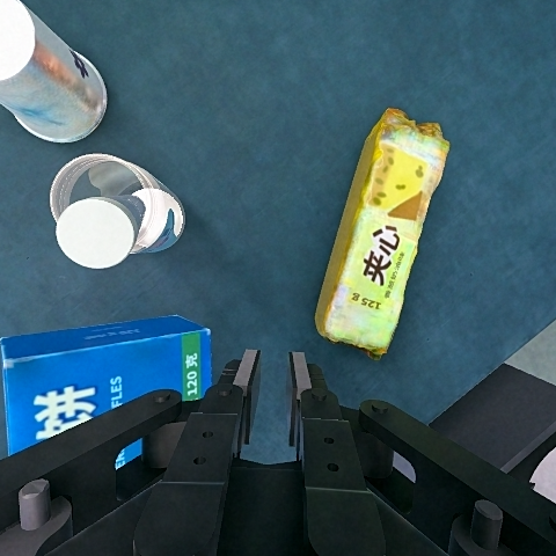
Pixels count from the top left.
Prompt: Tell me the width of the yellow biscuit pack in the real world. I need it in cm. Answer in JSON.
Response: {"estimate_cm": 6.9}

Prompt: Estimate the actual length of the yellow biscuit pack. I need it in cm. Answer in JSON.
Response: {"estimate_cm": 19.1}

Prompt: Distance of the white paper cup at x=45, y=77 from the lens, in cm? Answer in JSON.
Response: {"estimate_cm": 22.3}

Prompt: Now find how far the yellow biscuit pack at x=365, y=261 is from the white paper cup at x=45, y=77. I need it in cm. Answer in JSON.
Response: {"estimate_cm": 25.1}

